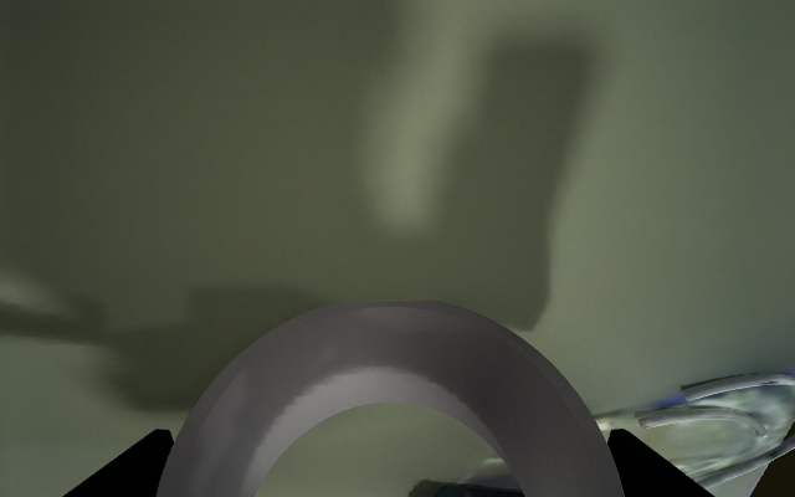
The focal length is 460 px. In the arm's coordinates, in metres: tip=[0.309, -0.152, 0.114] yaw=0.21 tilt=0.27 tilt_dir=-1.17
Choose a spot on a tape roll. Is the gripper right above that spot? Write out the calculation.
Tape roll: at (465, 359)
Going straight down, the gripper lands at: (386, 349)
Error right in the picture ≈ 0.020 m
Error up in the picture ≈ 0.003 m
Picture right, in the arm's axes = (cos(yaw), sin(yaw)) = (cos(0.21), sin(0.21)) = (0.978, 0.208)
Picture up, in the arm's axes = (-sin(yaw), cos(yaw)) = (-0.208, 0.978)
Move = error right × picture right + error up × picture up = 0.020 × (0.978, 0.208) + 0.003 × (-0.208, 0.978) = (0.019, 0.007) m
Goal = tip + move = (0.309, -0.152) + (0.019, 0.007) = (0.328, -0.145) m
Length of the move = √(0.019² + 0.007²) = 0.02025 m
Lined up (within 0.02 m)? 0.02025 ≥ 0.02, so no
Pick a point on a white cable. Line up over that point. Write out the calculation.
White cable: at (738, 415)
Going straight down, the gripper lands at: (386, 349)
Error right in the picture ≈ 0.124 m
Error up in the picture ≈ -0.049 m
Picture right, in the arm's axes = (cos(yaw), sin(yaw)) = (cos(0.21), sin(0.21)) = (0.978, 0.208)
Picture up, in the arm's axes = (-sin(yaw), cos(yaw)) = (-0.208, 0.978)
Move = error right × picture right + error up × picture up = 0.124 × (0.978, 0.208) + (-0.049) × (-0.208, 0.978) = (0.131, -0.022) m
Goal = tip + move = (0.309, -0.152) + (0.131, -0.022) = (0.440, -0.174) m
Length of the move = √(0.131² + (-0.022)²) = 0.133 m
Lined up before moving (within 0.02 m)? 0.133 ≥ 0.02, so no
